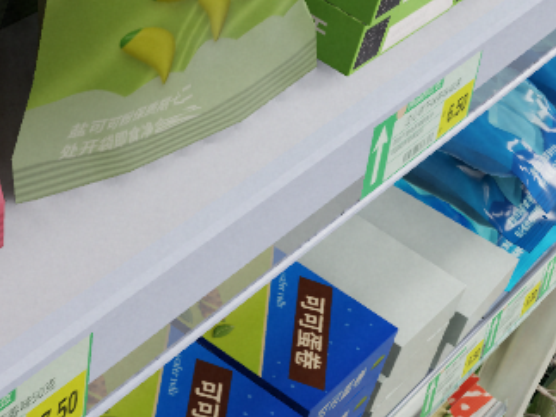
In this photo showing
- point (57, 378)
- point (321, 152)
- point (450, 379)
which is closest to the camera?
point (57, 378)

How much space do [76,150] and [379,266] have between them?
0.40 metres

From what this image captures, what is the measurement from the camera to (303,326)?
2.548 ft

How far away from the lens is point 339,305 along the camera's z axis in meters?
0.80

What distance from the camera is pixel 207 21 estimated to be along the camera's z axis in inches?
19.56

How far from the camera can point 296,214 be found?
55.1 cm

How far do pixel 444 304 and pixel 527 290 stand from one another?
0.19m

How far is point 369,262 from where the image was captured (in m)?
0.86

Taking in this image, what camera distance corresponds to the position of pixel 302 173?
53.4 centimetres

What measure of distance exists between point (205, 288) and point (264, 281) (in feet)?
0.13

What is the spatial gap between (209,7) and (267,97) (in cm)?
6.7

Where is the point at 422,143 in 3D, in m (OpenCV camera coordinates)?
(0.058, -0.026, 0.627)

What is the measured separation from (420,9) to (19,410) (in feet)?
0.82

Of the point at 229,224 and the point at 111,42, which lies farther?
the point at 229,224

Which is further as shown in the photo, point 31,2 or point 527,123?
point 527,123

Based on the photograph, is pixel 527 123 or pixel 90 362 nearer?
pixel 90 362

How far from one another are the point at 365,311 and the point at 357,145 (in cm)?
23.9

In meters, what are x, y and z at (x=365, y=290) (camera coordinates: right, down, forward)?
(0.047, 0.044, 0.842)

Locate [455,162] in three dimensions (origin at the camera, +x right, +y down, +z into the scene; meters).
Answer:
(0.108, -0.028, 0.963)

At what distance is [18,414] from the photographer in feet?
1.45

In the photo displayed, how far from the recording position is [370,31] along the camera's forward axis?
0.58 m

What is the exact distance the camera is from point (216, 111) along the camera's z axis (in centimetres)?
52.5

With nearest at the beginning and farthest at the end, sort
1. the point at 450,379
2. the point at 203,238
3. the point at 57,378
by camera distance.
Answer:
1. the point at 57,378
2. the point at 203,238
3. the point at 450,379
